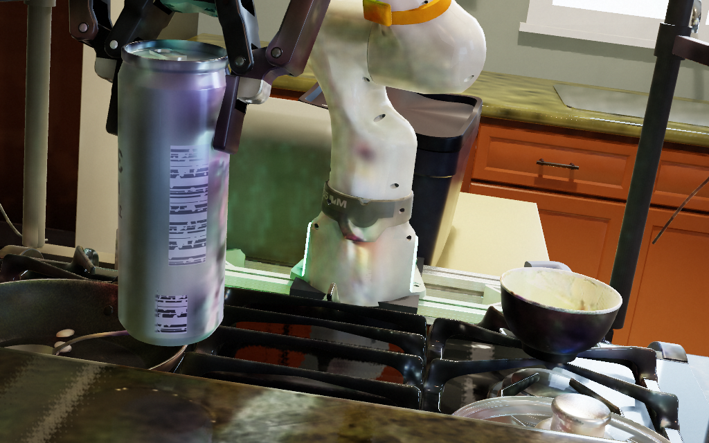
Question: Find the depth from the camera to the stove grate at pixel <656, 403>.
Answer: 89.1 cm

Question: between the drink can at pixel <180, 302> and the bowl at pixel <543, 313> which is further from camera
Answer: the bowl

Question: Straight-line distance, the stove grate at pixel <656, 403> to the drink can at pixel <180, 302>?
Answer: 53.0 cm

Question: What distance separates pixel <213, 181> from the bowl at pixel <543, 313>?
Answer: 45.8 cm

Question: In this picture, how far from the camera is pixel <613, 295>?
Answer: 94.1 cm

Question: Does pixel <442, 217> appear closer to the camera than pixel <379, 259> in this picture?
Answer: no

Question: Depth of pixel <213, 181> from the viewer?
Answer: 50.8 cm

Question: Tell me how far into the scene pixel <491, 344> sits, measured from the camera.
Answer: 105.1 cm

